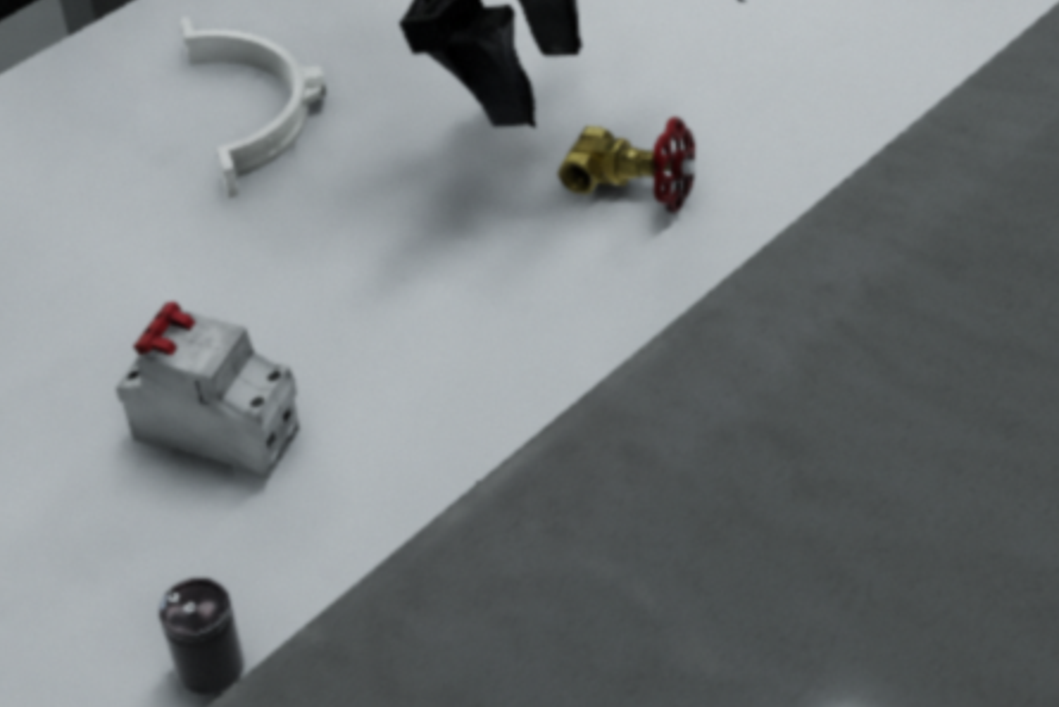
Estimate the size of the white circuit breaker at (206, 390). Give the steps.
True size ≈ 8.6 cm
Opposite edges: (133, 364), (299, 423)
Size in the image = √((299 − 133)² + (423 − 364)²) = 176 px
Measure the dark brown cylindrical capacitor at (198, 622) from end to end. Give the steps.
True size ≈ 5.3 cm
Opposite edges: (187, 578), (216, 694)
Size in the image = √((216 − 187)² + (694 − 578)²) = 120 px
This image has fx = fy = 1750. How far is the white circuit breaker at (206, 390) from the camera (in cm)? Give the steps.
Distance = focal length × true size ÷ size in the image = 1750 × 8.6 ÷ 176 = 85.5 cm
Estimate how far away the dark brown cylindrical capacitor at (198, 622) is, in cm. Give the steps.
Distance = focal length × true size ÷ size in the image = 1750 × 5.3 ÷ 120 = 77.3 cm
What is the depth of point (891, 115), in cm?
101.2
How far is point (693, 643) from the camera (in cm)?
64.8
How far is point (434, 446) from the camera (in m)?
0.84
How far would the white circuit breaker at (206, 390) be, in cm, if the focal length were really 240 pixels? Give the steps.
Distance = focal length × true size ÷ size in the image = 240 × 8.6 ÷ 176 = 11.7 cm
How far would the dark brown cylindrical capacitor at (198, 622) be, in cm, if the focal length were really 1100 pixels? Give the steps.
Distance = focal length × true size ÷ size in the image = 1100 × 5.3 ÷ 120 = 48.6 cm
